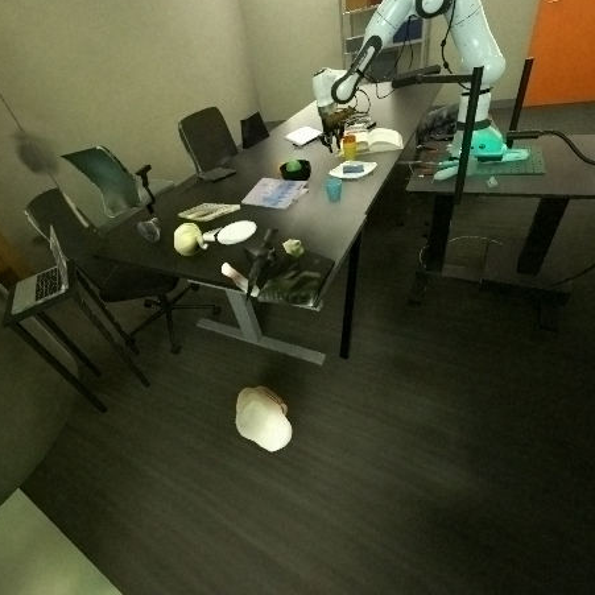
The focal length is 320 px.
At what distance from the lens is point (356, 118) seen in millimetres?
2409

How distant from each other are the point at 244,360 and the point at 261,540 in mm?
819

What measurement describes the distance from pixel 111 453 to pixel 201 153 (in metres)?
2.011

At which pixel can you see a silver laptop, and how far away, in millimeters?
(29,296), 1293 millimeters

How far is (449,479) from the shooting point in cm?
126.4

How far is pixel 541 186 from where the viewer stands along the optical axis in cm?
123.2

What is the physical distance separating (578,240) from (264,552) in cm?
245.4

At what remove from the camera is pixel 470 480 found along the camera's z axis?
1.252m

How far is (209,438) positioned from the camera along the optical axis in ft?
4.949

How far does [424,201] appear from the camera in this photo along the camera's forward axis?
2770 millimetres

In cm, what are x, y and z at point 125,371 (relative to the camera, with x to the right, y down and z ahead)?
(-105.0, 43.8, 188.7)

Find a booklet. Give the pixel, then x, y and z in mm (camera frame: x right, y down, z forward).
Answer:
[277,187], at (-112, -587, 1628)

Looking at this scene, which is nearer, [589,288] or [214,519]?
[214,519]

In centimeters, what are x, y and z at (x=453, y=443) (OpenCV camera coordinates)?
(61.4, 57.6, 134.9)

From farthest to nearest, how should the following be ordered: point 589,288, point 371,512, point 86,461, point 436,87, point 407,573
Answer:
point 436,87
point 589,288
point 86,461
point 371,512
point 407,573

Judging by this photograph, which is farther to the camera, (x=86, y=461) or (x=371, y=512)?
(x=86, y=461)

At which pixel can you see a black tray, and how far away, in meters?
(289, 276), 1.089 meters

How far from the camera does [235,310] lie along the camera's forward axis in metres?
1.726

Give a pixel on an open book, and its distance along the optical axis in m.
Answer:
(387, 137), 1.855 m

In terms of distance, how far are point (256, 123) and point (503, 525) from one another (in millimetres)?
2643

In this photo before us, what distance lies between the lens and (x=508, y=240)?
6.270 feet
